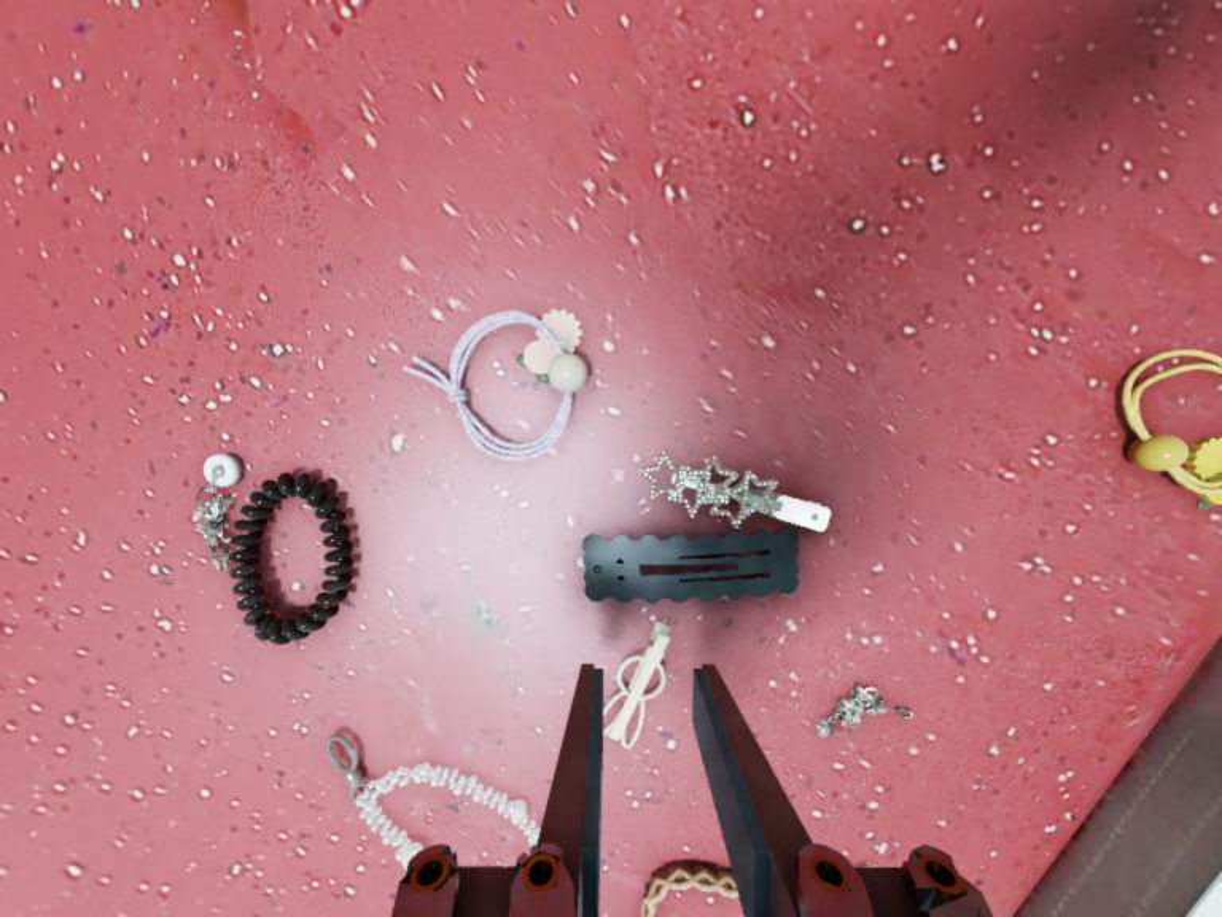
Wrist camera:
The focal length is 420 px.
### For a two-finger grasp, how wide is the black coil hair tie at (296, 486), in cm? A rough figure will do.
Something like 5 cm.

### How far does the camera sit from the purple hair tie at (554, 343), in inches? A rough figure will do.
Approximately 6 in.

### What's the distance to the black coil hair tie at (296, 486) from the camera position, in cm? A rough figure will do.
16 cm, roughly.

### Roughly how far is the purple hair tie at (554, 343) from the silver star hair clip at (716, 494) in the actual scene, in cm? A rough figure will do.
My estimate is 8 cm.

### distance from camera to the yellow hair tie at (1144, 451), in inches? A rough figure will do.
Approximately 6 in.

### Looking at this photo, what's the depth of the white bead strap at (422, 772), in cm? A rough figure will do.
It's roughly 17 cm from the lens.

